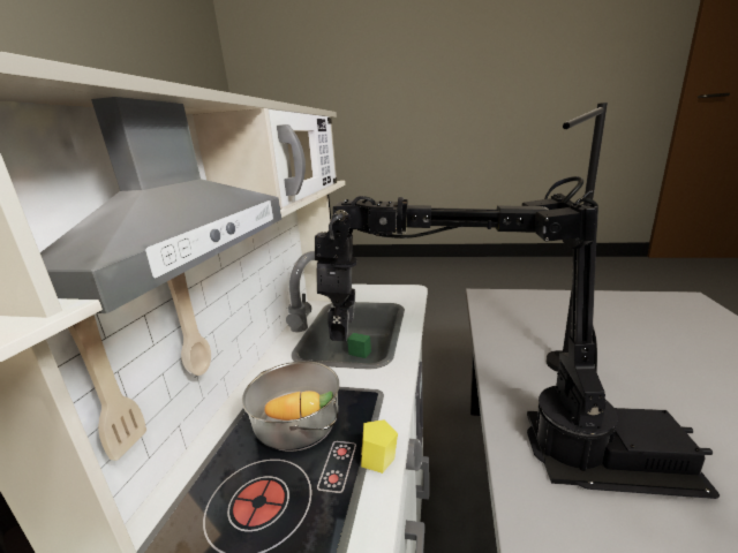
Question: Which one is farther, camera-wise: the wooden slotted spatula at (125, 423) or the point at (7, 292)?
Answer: wooden slotted spatula at (125, 423)

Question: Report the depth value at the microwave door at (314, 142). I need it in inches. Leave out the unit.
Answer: 24.9

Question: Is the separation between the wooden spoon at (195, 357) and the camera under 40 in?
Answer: yes

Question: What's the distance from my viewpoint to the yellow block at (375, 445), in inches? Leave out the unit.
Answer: 15.6

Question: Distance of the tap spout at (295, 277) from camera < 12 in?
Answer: no

